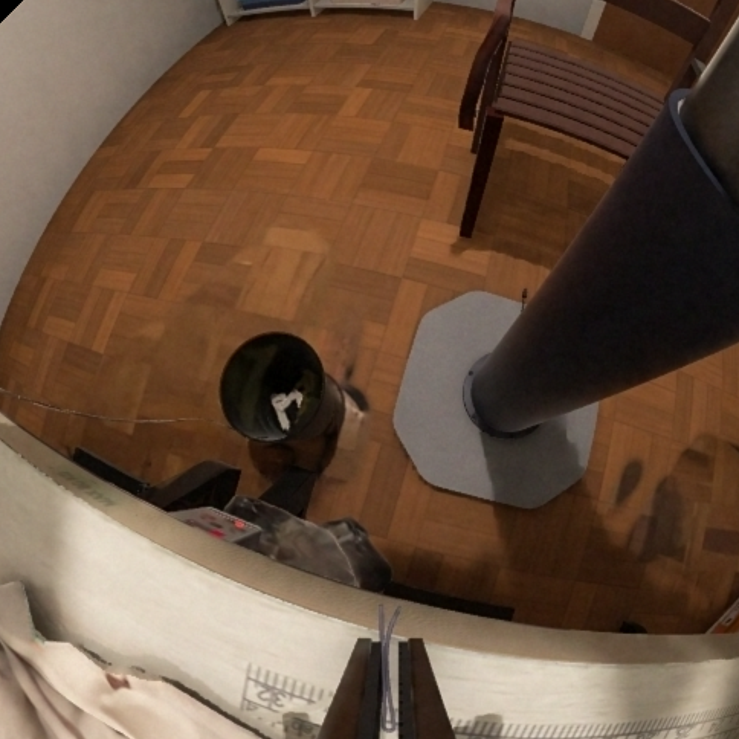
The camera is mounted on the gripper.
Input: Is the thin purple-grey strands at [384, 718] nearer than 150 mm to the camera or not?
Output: Yes
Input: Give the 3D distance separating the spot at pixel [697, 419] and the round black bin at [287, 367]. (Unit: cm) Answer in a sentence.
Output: The Euclidean distance from the spot at pixel [697, 419] to the round black bin at [287, 367] measures 115.1 cm.
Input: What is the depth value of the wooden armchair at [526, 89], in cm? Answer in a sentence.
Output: The wooden armchair at [526, 89] lies at roughly 59.9 cm from the camera.
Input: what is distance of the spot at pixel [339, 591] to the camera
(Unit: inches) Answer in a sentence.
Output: The estimated depth of the spot at pixel [339, 591] from the camera is 4.9 in.
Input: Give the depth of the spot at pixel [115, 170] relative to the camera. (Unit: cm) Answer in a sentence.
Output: Relative to the camera, the spot at pixel [115, 170] sits at a depth of 126.4 cm.
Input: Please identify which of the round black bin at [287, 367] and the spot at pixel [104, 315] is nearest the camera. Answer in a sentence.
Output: Checking the round black bin at [287, 367] against the spot at pixel [104, 315], the one with less depth is the round black bin at [287, 367].
